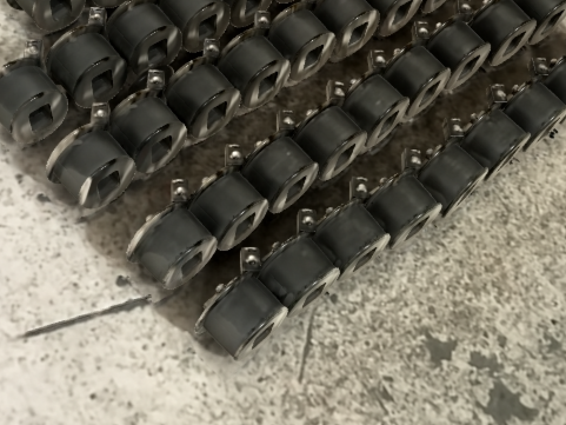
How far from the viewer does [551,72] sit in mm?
377

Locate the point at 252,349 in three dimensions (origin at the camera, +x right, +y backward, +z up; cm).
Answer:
(-1.2, -31.3, -5.6)

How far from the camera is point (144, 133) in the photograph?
32.9cm

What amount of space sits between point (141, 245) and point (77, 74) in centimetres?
8.7

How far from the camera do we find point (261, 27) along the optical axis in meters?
0.363

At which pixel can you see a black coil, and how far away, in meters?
(290, 273), 0.309 meters

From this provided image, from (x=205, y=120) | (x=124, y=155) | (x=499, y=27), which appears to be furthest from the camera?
(x=499, y=27)

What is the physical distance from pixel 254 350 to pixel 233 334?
0.025 meters

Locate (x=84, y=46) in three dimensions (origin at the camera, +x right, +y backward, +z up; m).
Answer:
(-0.089, -0.345, 0.074)

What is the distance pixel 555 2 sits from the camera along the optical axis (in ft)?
1.307

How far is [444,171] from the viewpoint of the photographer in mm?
342

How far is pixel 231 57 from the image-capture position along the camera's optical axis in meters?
0.357

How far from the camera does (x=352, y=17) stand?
375 mm

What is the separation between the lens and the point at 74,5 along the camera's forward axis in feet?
1.232

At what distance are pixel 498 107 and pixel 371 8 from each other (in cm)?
7.9

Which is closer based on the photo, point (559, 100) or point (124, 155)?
point (124, 155)

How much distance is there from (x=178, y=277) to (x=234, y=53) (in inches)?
4.33

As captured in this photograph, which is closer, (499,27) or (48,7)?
(48,7)
